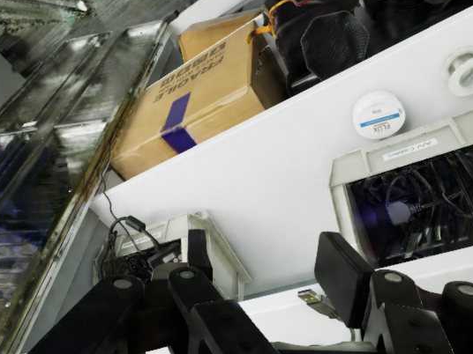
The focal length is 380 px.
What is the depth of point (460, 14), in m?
0.429
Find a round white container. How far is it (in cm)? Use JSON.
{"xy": [381, 105], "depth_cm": 47.6}
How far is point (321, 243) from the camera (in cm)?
15.7
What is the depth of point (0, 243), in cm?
63.9
